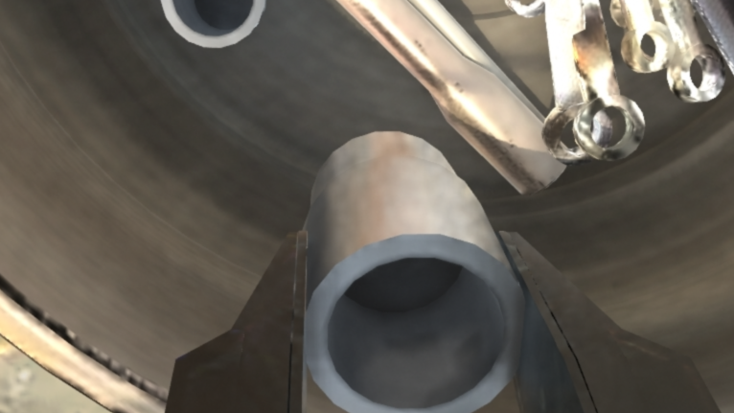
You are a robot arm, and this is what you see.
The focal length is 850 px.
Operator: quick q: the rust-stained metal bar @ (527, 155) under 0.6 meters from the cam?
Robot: yes
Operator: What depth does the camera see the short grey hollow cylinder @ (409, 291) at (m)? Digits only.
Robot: 0.124
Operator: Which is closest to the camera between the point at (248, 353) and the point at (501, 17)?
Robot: point at (248, 353)
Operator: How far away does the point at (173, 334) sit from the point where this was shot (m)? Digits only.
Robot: 0.196
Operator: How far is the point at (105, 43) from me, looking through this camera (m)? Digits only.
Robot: 0.267
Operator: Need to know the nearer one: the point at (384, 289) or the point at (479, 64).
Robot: point at (384, 289)
